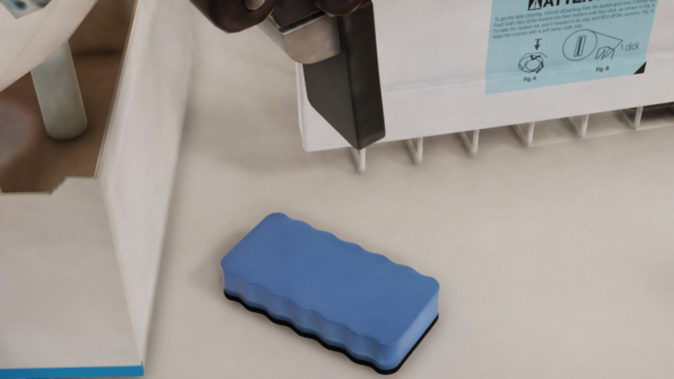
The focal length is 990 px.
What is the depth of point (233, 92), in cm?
66.9
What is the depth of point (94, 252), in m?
0.42
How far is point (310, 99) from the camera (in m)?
0.22
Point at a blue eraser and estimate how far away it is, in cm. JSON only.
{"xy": [341, 282], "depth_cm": 49.7}
